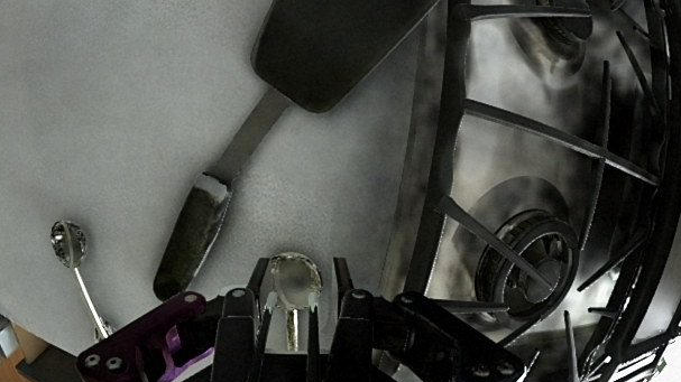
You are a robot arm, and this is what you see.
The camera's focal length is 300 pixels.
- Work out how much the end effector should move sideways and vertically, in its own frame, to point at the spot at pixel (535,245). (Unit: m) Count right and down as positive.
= (+0.217, +0.017)
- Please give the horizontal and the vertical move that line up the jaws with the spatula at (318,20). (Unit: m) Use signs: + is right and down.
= (+0.008, -0.141)
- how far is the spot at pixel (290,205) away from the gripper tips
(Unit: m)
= 0.059
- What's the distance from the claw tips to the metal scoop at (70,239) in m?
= 0.219
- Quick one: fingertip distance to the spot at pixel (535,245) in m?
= 0.227
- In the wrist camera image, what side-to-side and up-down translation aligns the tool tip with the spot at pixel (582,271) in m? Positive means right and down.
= (+0.340, +0.066)
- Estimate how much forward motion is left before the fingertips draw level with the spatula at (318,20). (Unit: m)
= 0.020
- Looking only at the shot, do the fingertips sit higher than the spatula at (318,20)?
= no
